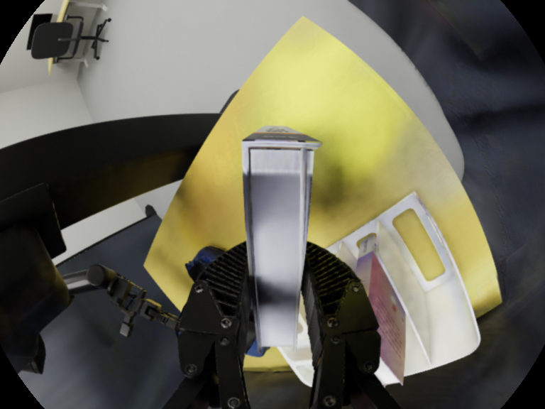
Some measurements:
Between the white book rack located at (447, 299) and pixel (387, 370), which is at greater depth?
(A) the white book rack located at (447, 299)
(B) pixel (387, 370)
(A)
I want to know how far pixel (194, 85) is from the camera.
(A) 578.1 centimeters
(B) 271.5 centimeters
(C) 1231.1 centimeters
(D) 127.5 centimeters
(D)
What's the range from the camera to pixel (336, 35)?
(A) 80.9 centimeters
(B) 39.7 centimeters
(A)
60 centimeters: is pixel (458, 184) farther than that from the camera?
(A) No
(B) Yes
(A)
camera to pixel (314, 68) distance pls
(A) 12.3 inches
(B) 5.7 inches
(A)
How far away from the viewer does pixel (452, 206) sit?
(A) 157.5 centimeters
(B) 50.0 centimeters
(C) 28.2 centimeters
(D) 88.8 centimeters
(C)
